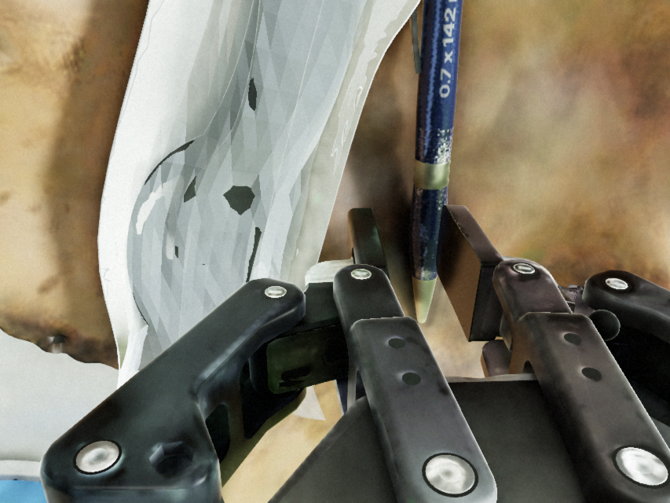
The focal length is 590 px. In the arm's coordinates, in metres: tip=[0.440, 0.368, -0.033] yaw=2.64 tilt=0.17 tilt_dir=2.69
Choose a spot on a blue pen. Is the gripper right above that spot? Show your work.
Blue pen: at (433, 182)
Going straight down, the gripper lands at: (386, 212)
Gap right in the image ≈ 0.009 m
Gap up in the image ≈ 0.014 m
Image right, in the arm's axes = (cos(yaw), sin(yaw)) = (cos(2.64), sin(2.64)) = (-0.877, 0.481)
Image up, in the arm's axes = (-sin(yaw), cos(yaw)) = (-0.481, -0.877)
Move = gap right * image right + gap up * image up = 0.009 * (-0.877, 0.481) + 0.014 * (-0.481, -0.877) = (-0.015, -0.008) m
New position = tip + move = (0.440, 0.368) + (-0.015, -0.008) = (0.425, 0.360) m
Length of the move = sqrt((-0.015)^2 + (-0.008)^2) = 0.017 m
Lined up (within 0.02 m)? 0.017 < 0.02, so yes
